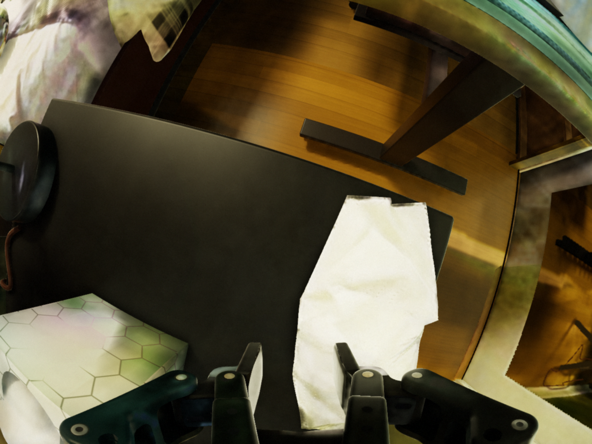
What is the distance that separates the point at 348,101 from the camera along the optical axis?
882mm

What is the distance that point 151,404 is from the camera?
0.064 meters

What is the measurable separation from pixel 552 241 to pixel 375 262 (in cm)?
92.5

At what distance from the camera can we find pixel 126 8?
1.167 ft

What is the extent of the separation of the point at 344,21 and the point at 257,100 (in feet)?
1.791

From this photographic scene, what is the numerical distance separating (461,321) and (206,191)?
103.5 cm

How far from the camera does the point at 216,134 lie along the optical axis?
0.665ft

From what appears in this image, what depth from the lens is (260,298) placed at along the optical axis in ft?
0.641

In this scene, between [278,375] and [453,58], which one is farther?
[453,58]

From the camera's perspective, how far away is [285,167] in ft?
0.658

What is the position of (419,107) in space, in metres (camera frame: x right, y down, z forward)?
(0.270, -0.249, 0.502)

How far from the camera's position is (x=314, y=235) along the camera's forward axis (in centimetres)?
19.8

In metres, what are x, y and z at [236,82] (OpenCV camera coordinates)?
(-0.223, -0.523, 0.888)

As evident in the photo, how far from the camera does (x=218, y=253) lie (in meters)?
0.197

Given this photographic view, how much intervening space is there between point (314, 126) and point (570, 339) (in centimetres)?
104.0

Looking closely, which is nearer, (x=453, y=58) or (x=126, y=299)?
(x=126, y=299)

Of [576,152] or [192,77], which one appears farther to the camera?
[192,77]
